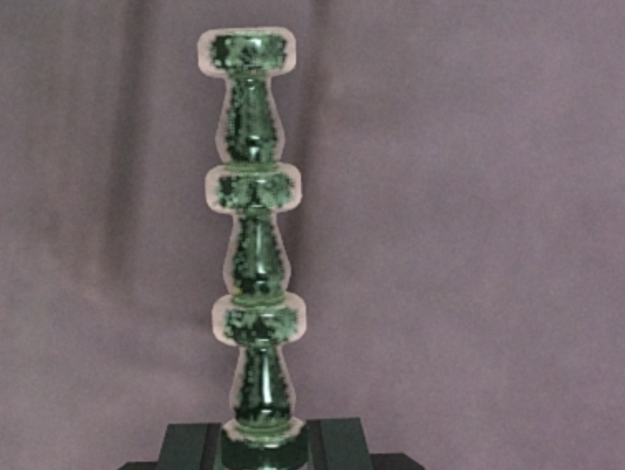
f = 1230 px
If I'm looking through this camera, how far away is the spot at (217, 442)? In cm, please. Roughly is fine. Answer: Somewhere near 15 cm.
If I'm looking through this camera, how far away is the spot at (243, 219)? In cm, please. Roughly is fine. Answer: Somewhere near 15 cm.
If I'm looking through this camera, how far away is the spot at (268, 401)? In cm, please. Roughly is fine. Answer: Somewhere near 15 cm.
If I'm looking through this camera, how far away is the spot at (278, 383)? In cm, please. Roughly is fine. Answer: Somewhere near 15 cm.
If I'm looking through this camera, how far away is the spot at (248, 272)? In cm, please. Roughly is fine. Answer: Somewhere near 15 cm.
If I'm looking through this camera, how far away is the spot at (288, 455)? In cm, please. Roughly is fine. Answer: Somewhere near 15 cm.
